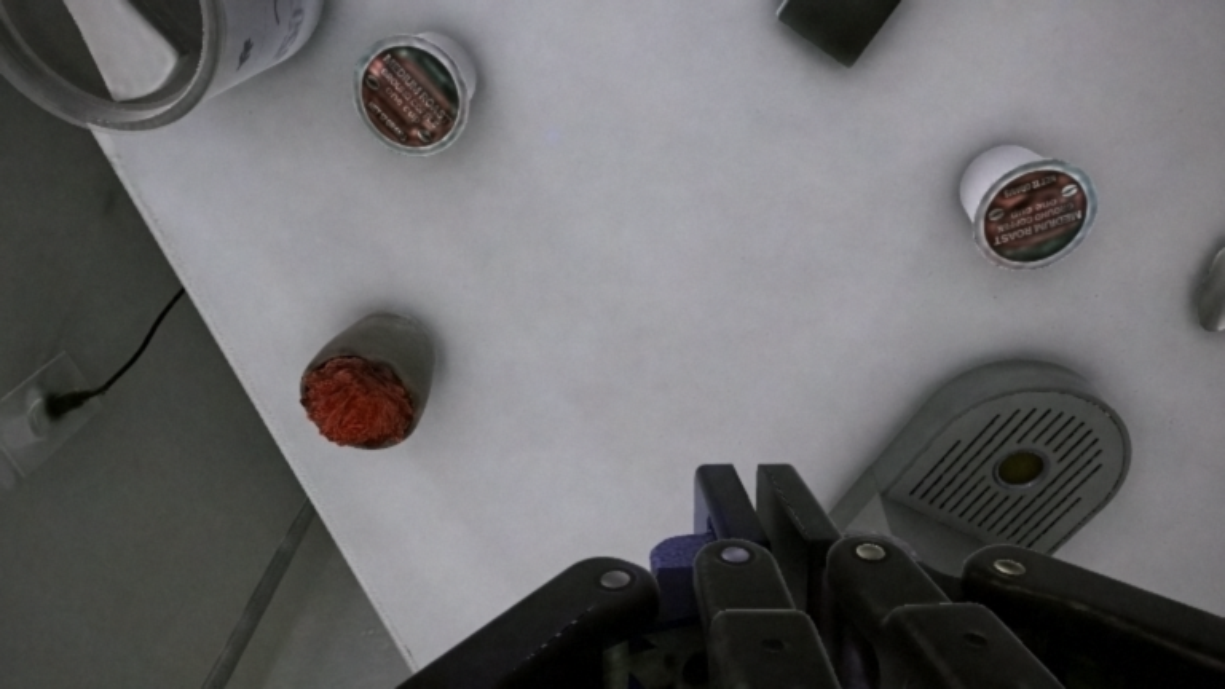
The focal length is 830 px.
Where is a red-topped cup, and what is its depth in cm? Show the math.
Pixel: (372, 393)
Edges: (323, 435), (428, 329)
Size in the image = sqrt((428 - 323)^2 + (435 - 329)^2) = 149 px
Real size ≈ 7.8 cm
Distance = focal length * real size / size in the image = 830 * 7.8 / 149 = 43.4 cm
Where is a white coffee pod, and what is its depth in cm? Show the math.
Pixel: (418, 107)
Edges: (413, 35), (413, 155)
Size in the image = 155 - 35 = 120 px
Real size ≈ 4.9 cm
Distance = focal length * real size / size in the image = 830 * 4.9 / 120 = 33.9 cm
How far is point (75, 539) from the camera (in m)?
0.80
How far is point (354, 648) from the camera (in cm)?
103.0
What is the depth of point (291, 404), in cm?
48.6
